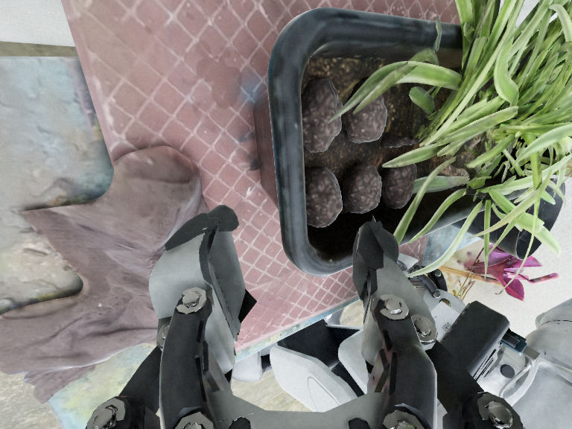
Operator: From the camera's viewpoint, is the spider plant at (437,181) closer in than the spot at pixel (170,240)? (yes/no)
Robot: no
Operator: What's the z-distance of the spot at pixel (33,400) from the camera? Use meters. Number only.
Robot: 0.942
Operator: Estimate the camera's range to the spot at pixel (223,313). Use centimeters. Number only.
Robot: 9.6
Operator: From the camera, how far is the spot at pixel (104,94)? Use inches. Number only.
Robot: 8.6
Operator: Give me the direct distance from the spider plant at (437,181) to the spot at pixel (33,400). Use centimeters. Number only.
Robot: 148.0
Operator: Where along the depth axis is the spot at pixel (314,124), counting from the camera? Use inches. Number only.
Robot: 7.6
